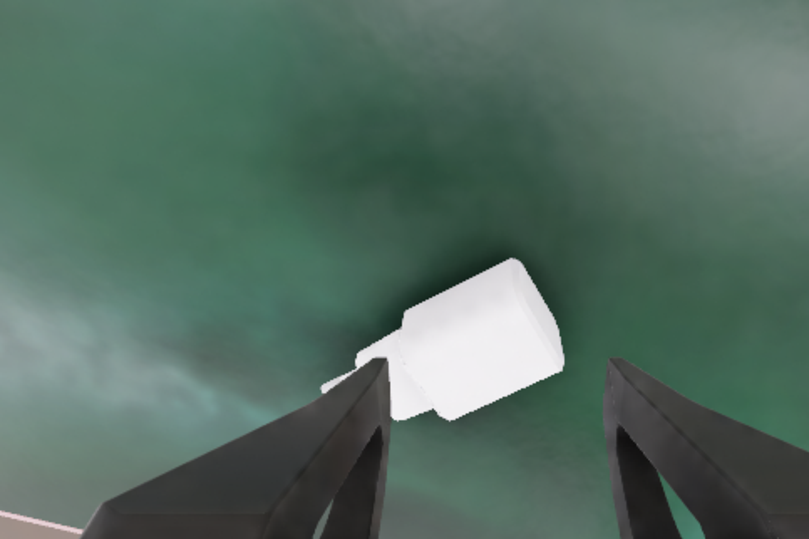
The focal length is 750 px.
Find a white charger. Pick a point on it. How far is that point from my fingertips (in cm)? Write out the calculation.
Where the fingertips would meet: pixel (497, 383), depth ≈ 15.3 cm
White charger: pixel (499, 315), depth ≈ 25.1 cm
Ahead = object depth − fingertip depth = 25.1 − 15.3 = 9.8 cm
Right of the fingertips ≈ 0.3 cm
Down from the fingertips ≈ -1.2 cm
Straight-line distance = √(ahead² + right² + down²) = √(9.8² + 0.3² + (-1.2)²) = 9.9 cm
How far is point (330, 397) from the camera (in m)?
0.118
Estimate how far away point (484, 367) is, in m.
0.260
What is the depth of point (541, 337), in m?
0.255
